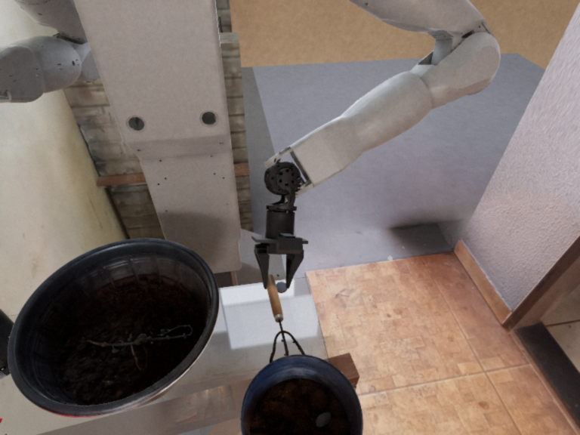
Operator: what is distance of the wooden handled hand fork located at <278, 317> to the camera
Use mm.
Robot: 730
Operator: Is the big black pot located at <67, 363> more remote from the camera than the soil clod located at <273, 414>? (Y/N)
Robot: Y.
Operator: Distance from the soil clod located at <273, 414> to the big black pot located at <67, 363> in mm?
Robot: 371
